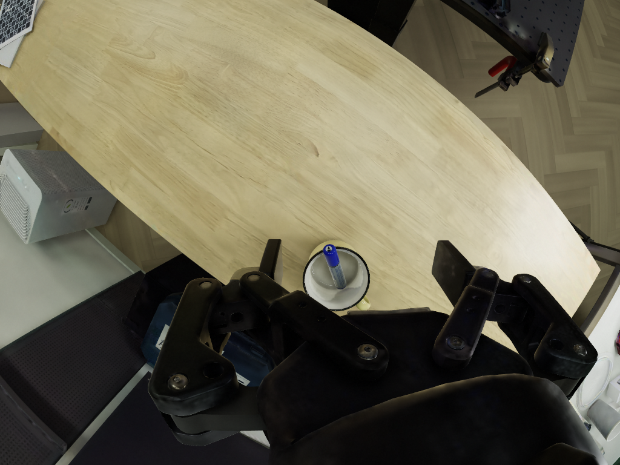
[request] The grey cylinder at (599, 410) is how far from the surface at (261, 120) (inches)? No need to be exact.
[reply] Approximately 46in
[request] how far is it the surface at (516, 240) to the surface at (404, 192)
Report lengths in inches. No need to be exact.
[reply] Approximately 10in
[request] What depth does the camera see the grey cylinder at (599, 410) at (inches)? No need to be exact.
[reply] Approximately 19in
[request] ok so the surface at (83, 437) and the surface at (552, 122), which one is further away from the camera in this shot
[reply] The surface at (552, 122)
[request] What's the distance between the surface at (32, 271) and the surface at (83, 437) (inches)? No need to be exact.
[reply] Approximately 25in
